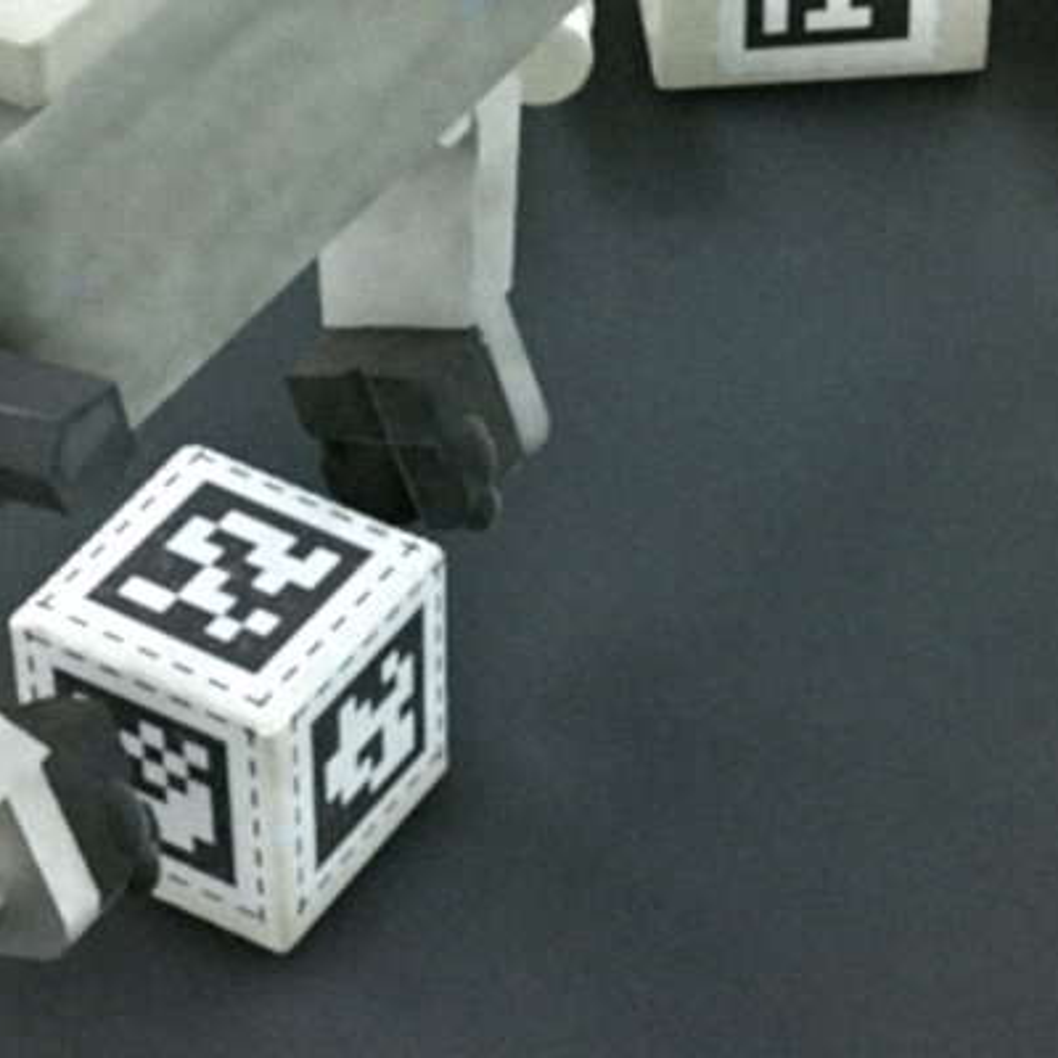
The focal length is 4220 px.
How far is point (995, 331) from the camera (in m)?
0.467
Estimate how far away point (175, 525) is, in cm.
39.7
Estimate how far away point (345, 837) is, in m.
0.398
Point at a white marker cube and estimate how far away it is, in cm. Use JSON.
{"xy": [271, 755], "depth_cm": 37.9}
